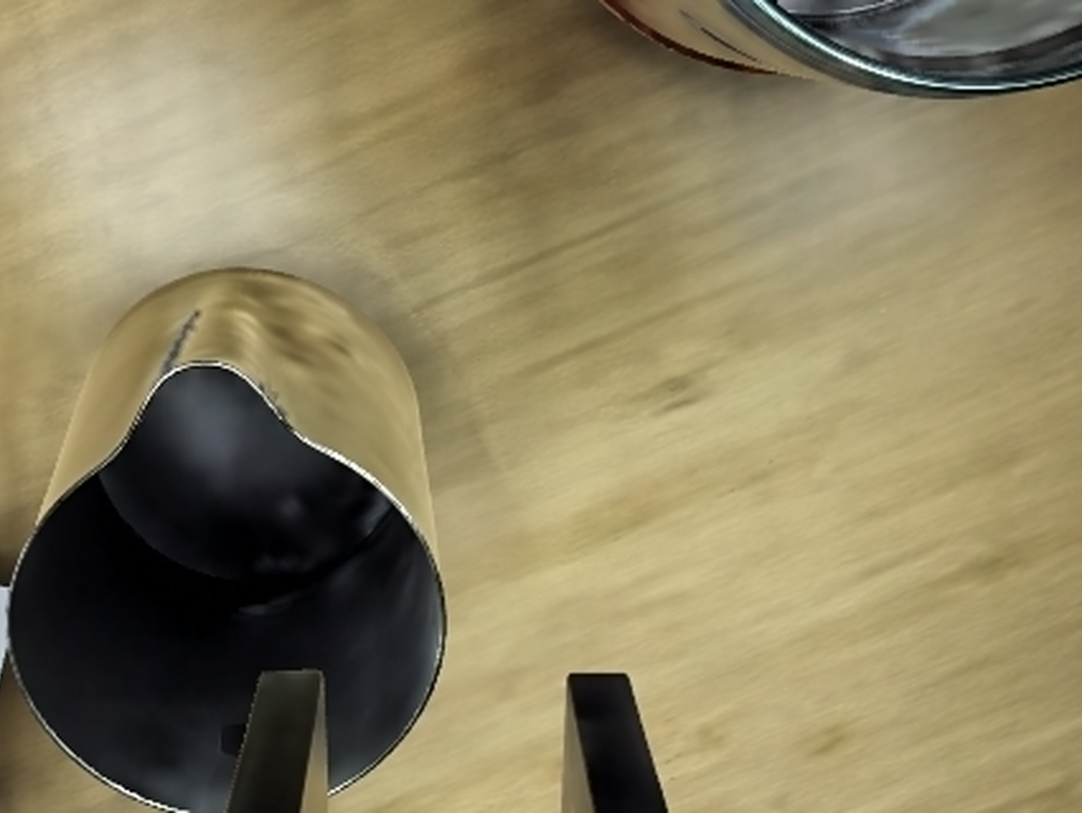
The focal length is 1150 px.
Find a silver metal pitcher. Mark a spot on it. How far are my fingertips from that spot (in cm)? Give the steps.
Where the fingertips would meet: pixel (445, 736), depth ≈ 14.0 cm
Silver metal pitcher: pixel (146, 544), depth ≈ 26.3 cm
Forward = object depth − fingertip depth = 26.3 − 14.0 = 12.3 cm
Right of the fingertips ≈ -6.8 cm
Down from the fingertips ≈ -0.8 cm
Straight-line distance = √(forward² + right² + down²) = √(12.3² + (-6.8)² + (-0.8)²) = 14.1 cm
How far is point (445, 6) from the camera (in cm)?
23.3
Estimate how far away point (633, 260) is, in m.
0.25
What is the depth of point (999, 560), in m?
0.29
